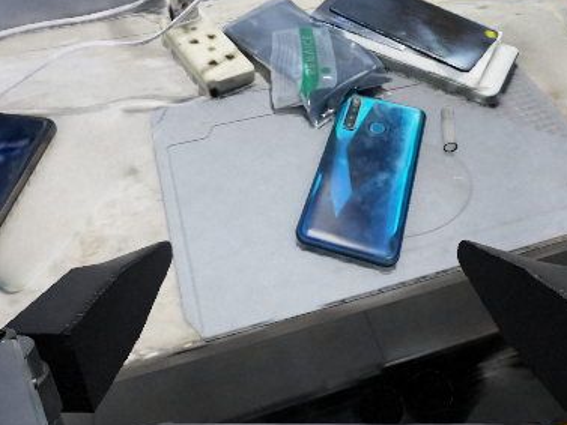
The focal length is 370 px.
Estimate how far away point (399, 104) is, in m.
0.33
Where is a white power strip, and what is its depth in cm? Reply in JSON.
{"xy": [215, 56], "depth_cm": 34.8}
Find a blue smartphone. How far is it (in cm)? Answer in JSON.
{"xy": [381, 152], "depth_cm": 30.1}
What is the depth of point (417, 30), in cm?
35.0
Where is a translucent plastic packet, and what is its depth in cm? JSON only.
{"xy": [306, 78], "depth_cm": 32.4}
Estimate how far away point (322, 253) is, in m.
0.27
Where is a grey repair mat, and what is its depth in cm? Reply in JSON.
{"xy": [235, 238], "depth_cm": 27.3}
